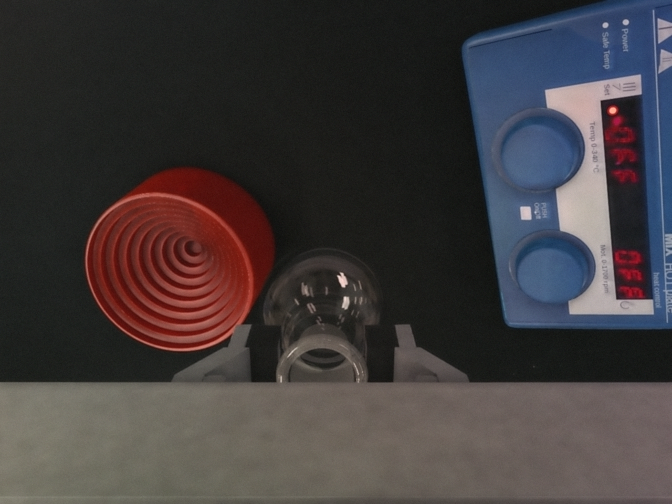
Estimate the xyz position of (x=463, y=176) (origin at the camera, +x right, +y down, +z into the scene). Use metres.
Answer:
(0.072, -0.043, 0.328)

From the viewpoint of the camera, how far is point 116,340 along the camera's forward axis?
397 millimetres

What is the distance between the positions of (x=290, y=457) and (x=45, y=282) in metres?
0.330

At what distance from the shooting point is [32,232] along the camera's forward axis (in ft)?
1.219

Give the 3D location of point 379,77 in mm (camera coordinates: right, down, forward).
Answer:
(23, -94, 313)

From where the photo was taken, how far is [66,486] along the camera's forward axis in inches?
4.10

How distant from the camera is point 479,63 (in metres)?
0.276

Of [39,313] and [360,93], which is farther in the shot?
[39,313]

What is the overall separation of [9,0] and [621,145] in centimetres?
32.6

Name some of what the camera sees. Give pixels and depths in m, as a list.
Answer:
- red flask stand [197, 230]: 0.331 m

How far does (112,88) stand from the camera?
33.0cm

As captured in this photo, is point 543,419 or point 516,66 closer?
point 543,419

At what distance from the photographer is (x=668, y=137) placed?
0.841 feet

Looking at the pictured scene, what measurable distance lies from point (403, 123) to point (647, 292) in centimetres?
15.2

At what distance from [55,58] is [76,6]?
0.032 meters

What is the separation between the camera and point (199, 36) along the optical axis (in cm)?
31.4

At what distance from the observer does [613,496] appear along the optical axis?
10.2cm

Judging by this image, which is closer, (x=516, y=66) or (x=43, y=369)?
(x=516, y=66)
